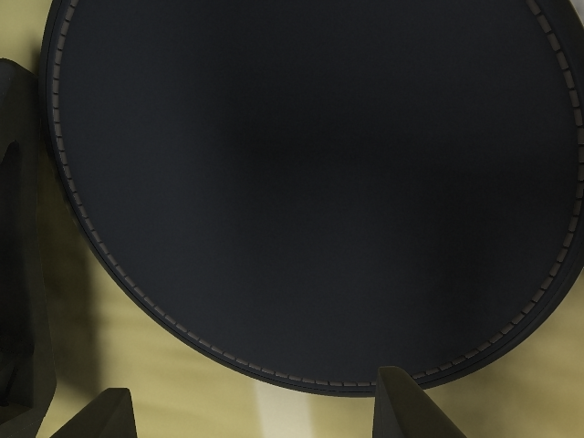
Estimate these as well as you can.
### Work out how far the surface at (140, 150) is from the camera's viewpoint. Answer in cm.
14.4 cm

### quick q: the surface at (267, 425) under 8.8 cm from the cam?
no

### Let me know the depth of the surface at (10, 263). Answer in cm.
15.2 cm

